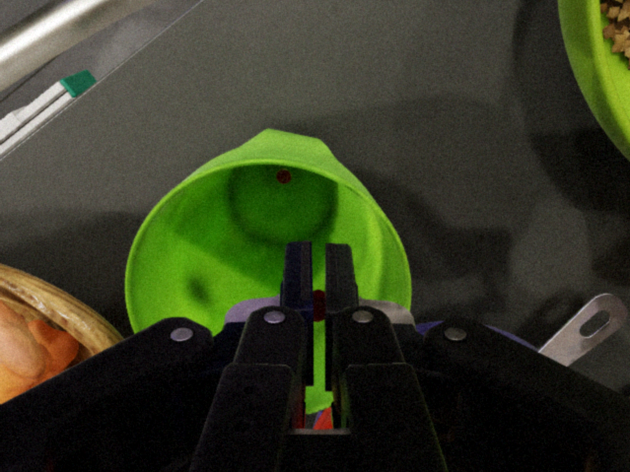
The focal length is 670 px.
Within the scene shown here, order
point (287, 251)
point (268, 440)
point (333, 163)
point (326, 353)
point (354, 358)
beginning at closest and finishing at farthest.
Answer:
1. point (268, 440)
2. point (354, 358)
3. point (326, 353)
4. point (287, 251)
5. point (333, 163)

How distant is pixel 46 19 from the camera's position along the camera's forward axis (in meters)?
0.352

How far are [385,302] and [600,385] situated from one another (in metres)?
0.051

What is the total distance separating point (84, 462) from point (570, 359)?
213 millimetres

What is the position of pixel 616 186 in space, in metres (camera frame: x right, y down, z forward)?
(0.138, -0.023, 0.306)

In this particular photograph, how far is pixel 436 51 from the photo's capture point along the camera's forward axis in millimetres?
284

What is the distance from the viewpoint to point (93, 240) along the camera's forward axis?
31.3 centimetres

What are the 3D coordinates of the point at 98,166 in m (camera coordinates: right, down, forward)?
(-0.097, -0.031, 0.300)

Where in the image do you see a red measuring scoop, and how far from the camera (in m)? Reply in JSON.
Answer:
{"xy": [566, 341], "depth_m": 0.271}

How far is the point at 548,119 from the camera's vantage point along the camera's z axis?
0.295 meters

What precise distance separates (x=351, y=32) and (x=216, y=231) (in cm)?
10.1

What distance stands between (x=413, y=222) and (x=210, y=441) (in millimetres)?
227

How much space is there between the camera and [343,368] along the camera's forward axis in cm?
11.9

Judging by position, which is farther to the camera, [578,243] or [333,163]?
[578,243]

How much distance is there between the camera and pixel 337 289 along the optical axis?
0.150m

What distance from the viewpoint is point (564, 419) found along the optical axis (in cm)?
10.8

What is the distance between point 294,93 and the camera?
0.951 ft

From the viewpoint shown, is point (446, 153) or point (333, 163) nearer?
point (333, 163)
